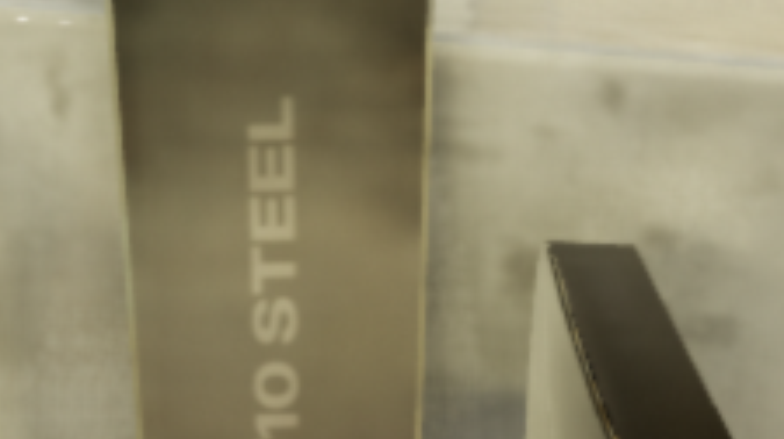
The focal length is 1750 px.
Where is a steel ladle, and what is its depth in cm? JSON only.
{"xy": [256, 384], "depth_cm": 12.8}
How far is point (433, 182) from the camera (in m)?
0.125
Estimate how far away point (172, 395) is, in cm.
12.8
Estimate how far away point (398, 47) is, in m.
0.119
